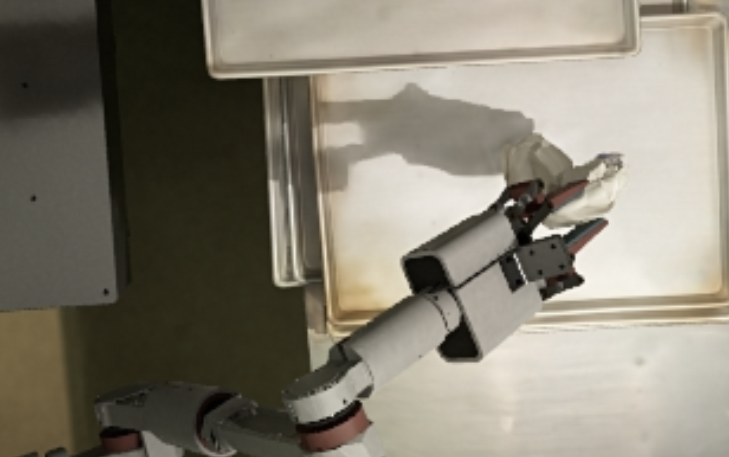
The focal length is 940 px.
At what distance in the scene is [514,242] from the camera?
733mm

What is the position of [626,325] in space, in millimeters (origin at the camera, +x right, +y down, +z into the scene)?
(285, 105, 1120)

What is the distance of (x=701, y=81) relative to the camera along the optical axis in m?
1.092

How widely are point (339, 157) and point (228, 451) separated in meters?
0.397

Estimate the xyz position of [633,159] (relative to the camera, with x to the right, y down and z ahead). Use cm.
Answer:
(29.1, -7.8, 109.0)

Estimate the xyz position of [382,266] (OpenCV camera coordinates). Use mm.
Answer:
(17, 41, 1068)

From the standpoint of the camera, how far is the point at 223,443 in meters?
0.722

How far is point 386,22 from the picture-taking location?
100.4 centimetres

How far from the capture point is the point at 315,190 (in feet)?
3.427

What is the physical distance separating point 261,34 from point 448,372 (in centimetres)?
45.2

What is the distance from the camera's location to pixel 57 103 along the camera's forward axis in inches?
58.53

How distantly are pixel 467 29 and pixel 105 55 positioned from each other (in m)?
0.768

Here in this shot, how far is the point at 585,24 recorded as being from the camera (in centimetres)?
103.8

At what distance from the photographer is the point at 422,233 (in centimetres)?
106.9

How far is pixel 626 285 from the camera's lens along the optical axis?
1.104 metres

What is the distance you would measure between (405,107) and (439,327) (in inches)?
17.02
